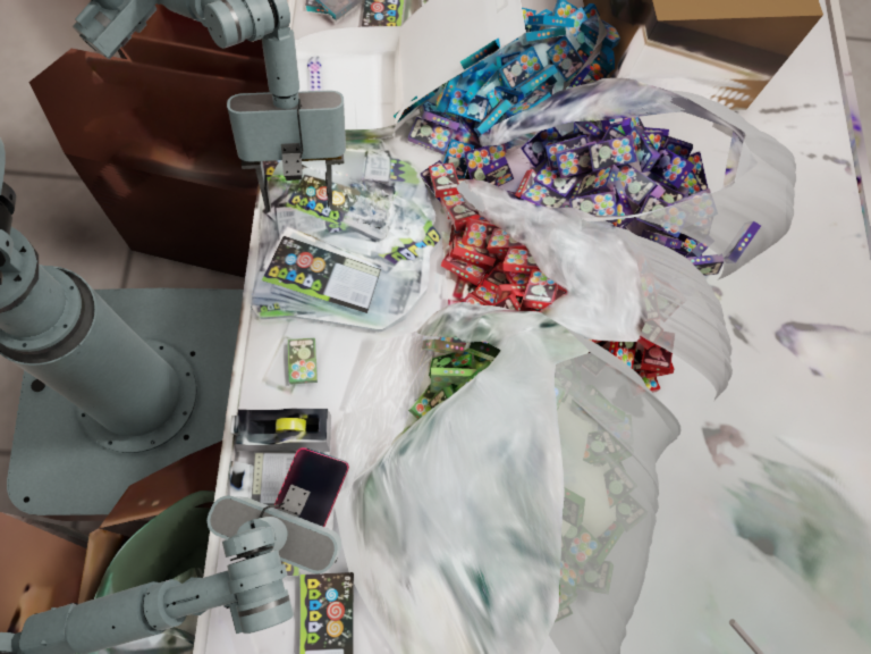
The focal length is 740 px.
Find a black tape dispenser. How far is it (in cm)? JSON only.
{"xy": [253, 427], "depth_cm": 118.7}
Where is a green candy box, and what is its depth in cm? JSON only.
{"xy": [309, 374], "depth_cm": 124.6}
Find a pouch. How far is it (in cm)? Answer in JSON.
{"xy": [315, 267], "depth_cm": 128.9}
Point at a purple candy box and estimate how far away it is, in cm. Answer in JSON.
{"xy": [664, 166], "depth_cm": 128.7}
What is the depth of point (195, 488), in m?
1.269
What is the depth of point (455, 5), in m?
1.307
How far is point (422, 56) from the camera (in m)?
1.346
